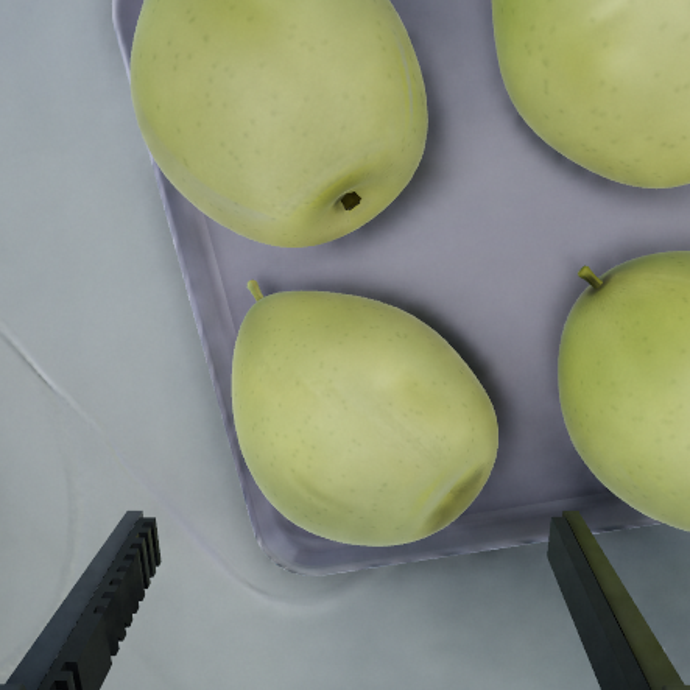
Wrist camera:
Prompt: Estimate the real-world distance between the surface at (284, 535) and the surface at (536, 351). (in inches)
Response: 5 inches

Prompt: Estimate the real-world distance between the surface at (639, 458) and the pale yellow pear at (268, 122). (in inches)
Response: 5 inches

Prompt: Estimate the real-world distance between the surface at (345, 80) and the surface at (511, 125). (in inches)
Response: 3 inches

